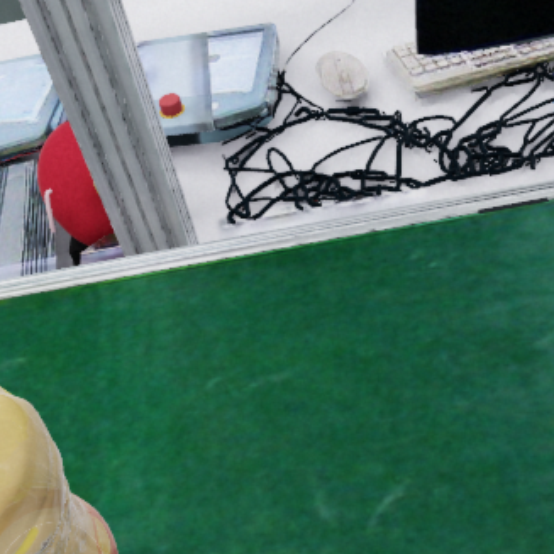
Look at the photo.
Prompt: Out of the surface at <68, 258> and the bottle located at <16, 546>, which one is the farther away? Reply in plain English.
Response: Looks like the surface at <68, 258>.

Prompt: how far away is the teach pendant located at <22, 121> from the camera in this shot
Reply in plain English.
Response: The teach pendant located at <22, 121> sits about 1.112m away.

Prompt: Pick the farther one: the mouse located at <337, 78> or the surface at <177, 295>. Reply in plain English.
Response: The mouse located at <337, 78>, by depth.

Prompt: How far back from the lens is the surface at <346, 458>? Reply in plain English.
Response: Somewhere near 0.487m.

